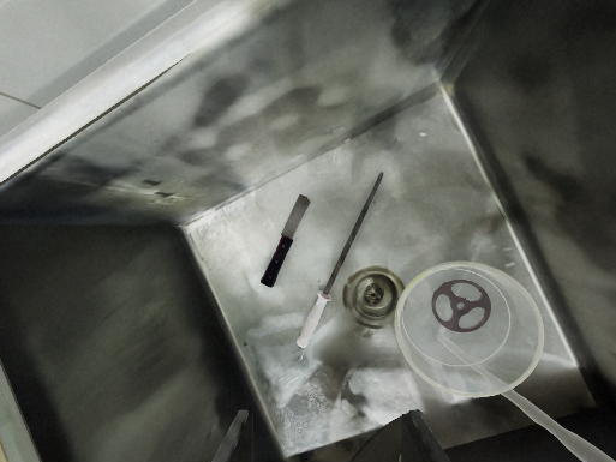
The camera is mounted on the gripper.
The straight-line distance between the dark wheel plate at pixel column 449, row 323 and the drain at pixel column 375, row 303 is one hundred forty-two millimetres.
The straight-line distance between the point at column 225, row 418 and the honing steel at pixel column 309, row 327 is two hundred twelve millimetres.
The straight-line distance between the point at column 5, row 346 and the point at column 256, row 148 is three hundred forty-eight millimetres.
